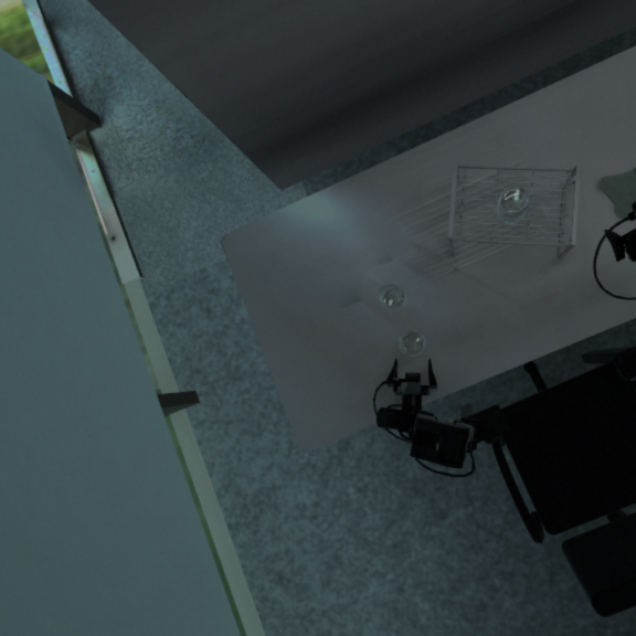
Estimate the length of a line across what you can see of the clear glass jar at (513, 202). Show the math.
Physical size: about 10.3 cm
Edges: (513, 186), (513, 224)
Size in pixels = 224 - 186 = 38 px
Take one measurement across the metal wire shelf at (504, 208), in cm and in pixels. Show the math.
Physical size: about 33.8 cm
Edges: (450, 205), (577, 213)
Size in pixels = sqrt((577 - 450)^2 + (213 - 205)^2) = 127 px
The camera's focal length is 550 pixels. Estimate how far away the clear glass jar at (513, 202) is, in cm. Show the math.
Depth = focal length * physical size / size in pixels = 550 * 10.3 / 38 = 149.1 cm
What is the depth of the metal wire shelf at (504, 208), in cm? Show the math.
Depth = focal length * physical size / size in pixels = 550 * 33.8 / 127 = 146.4 cm
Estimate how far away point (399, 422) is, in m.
1.504
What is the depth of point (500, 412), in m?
1.612
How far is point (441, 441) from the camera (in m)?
1.246
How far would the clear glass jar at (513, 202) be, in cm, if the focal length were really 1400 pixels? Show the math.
Depth = focal length * physical size / size in pixels = 1400 * 10.3 / 38 = 379.5 cm
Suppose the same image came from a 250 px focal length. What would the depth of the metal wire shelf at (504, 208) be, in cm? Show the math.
Depth = focal length * physical size / size in pixels = 250 * 33.8 / 127 = 66.5 cm
